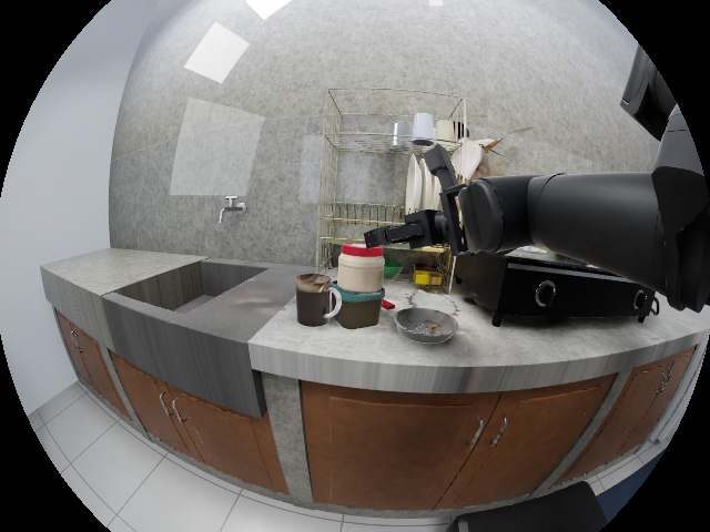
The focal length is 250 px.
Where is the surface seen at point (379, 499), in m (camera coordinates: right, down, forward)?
(0.077, 0.717, 0.523)

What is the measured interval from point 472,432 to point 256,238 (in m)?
0.996

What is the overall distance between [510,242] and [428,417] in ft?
1.292

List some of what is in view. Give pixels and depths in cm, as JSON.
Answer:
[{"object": "cream container", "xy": [350, 268], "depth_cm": 45.2}, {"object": "pale blue cup", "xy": [422, 128], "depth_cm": 62.0}, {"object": "round ashtray", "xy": [415, 317], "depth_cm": 51.9}, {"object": "yellow sponge", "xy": [428, 279], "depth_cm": 75.8}, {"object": "green lidded container", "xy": [355, 319], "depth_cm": 46.4}]

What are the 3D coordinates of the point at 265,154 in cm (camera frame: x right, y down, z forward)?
(-36.3, -45.3, 89.8)

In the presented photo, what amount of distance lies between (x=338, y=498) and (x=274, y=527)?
0.291 meters

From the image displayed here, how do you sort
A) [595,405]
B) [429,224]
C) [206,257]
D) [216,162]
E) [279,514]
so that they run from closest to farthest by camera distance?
[429,224]
[595,405]
[279,514]
[216,162]
[206,257]

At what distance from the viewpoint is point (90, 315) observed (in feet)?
1.594

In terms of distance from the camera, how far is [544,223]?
0.166 metres

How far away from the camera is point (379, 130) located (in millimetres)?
829

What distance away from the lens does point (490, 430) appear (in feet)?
1.391

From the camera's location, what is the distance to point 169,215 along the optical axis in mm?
1014

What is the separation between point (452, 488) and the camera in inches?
19.26

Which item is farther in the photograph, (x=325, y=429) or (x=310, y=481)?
(x=310, y=481)

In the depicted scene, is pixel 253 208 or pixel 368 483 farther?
pixel 253 208

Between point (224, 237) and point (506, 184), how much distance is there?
3.538 feet

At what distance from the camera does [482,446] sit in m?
0.437

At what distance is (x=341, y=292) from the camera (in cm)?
45.9
